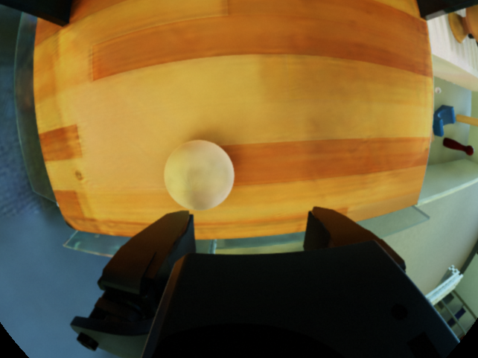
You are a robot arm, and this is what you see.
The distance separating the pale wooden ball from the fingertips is 4 cm.
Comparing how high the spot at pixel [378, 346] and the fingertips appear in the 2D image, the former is lower.
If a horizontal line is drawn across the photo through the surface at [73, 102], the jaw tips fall below it.
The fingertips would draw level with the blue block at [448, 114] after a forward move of 13 cm.
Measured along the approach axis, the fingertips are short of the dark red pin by 14 cm.
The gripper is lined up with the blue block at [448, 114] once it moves 36 cm right and 8 cm up.
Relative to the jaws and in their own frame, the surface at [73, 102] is 14 cm left, 7 cm up and 5 cm forward.
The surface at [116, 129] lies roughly 12 cm from the fingertips.
